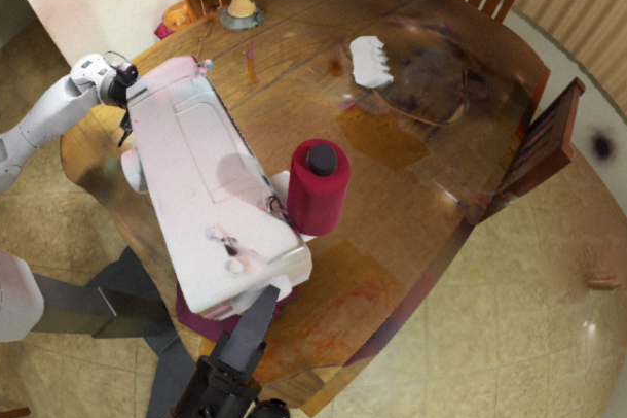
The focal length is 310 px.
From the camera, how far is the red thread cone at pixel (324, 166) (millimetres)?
194

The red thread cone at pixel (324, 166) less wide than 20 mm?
no

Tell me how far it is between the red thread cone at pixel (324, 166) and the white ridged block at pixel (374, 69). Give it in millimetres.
672

